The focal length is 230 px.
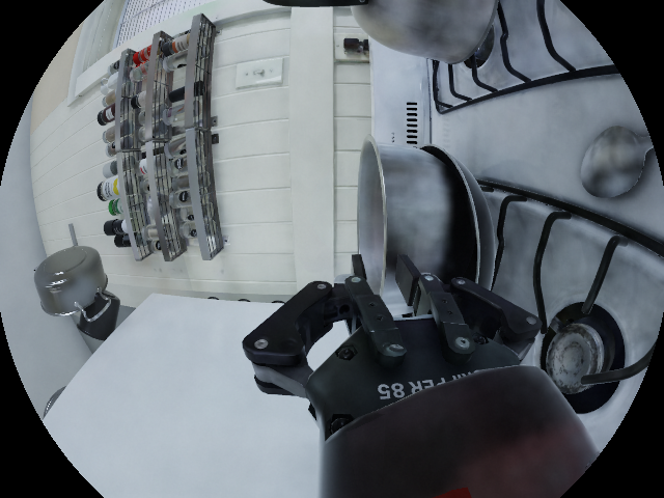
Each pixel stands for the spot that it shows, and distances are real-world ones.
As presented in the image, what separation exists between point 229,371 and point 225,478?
0.20 meters

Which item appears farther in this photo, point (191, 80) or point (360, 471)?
point (191, 80)

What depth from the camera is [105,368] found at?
0.901 ft

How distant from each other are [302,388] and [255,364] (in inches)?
0.78

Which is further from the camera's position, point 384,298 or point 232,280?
point 232,280

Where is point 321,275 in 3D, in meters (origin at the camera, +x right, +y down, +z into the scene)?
(-0.028, 0.068, 0.594)

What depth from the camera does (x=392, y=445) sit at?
3.0 cm

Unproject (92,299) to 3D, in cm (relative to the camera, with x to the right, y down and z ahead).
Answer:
(-59.9, 12.6, 35.1)

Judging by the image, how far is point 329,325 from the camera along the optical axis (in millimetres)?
122

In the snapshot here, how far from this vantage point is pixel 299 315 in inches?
3.70

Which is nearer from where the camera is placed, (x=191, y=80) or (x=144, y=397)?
(x=144, y=397)

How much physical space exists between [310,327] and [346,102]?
51.1 cm

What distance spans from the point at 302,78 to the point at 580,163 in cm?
51.8

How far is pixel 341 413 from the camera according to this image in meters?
0.05

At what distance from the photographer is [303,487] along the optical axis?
175 millimetres

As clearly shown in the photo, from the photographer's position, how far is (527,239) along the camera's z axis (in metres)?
0.19

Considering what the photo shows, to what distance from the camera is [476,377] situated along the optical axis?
0.04 meters

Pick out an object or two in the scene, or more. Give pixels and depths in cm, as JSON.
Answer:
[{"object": "spice bottle", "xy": [169, 47], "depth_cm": 30.4}, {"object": "stove grate", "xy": [547, 229], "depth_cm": 11.6}, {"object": "silver spoon", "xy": [585, 180], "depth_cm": 8.6}, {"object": "seasoning bottle", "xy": [106, 194], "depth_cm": 42.8}]
